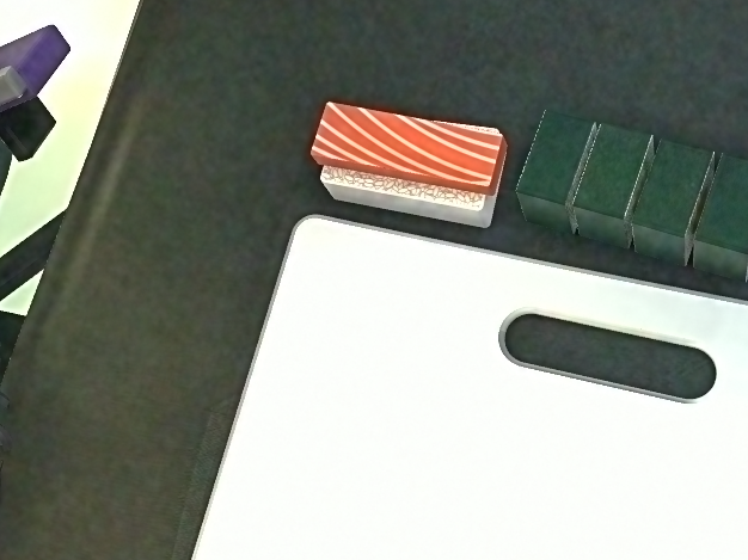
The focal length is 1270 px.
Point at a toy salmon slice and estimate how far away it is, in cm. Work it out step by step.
Position in the image: (437, 155)
Endpoints: (316, 131), (501, 165)
Apparent span = √((501 − 316)² + (165 − 131)²) = 188 px
Physical span ≈ 7.9 cm
Distance from the camera = focal length × physical span / apparent span = 1270 × 7.9 / 188 = 53.4 cm
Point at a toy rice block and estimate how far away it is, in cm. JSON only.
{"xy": [446, 200], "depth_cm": 51.1}
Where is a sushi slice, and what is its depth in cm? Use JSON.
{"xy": [736, 194], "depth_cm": 46.6}
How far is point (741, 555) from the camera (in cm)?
45.2
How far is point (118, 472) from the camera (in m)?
0.531
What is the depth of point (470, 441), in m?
0.491
